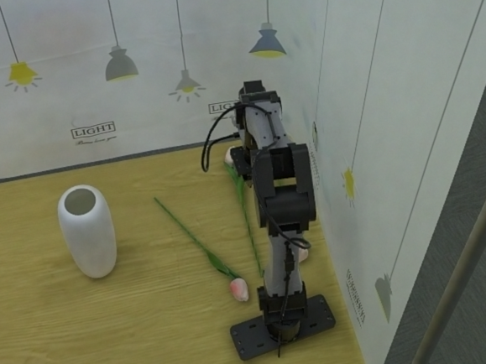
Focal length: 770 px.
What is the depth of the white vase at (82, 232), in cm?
147.8
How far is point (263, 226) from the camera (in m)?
1.220
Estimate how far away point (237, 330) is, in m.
1.486
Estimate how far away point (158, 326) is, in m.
1.519
